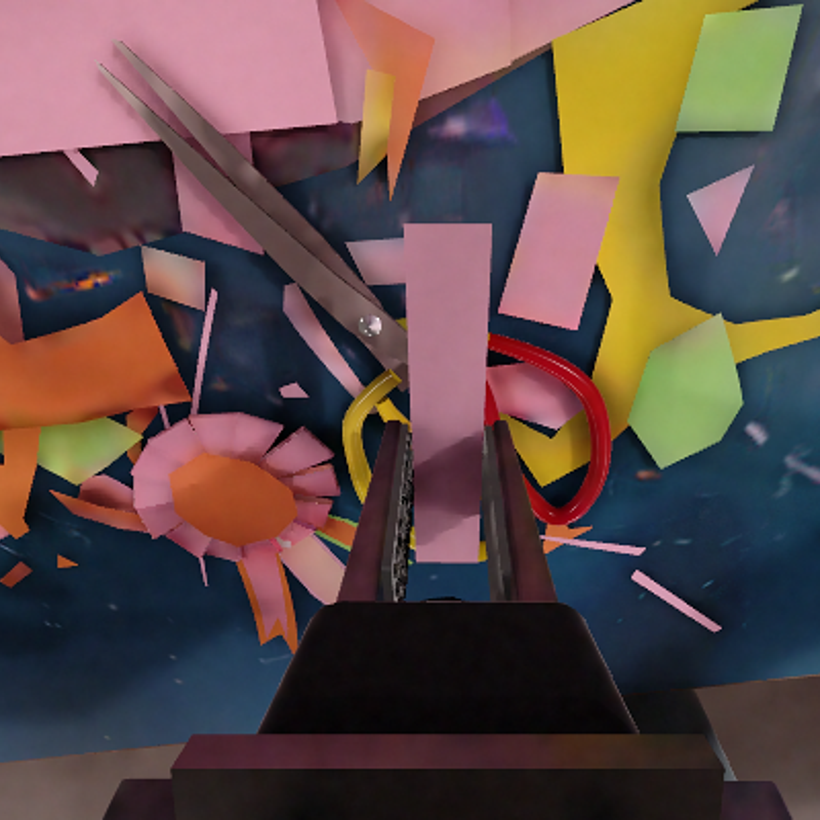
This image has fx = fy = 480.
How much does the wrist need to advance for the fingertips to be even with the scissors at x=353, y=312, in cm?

4.6

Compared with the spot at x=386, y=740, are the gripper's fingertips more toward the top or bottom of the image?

Top.

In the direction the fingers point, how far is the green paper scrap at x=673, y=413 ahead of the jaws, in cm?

4.9

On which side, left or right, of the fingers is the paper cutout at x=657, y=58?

right

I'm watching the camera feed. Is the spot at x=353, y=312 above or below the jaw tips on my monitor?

Above.

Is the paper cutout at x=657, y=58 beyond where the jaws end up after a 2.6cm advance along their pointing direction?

Yes.

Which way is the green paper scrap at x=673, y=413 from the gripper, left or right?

right

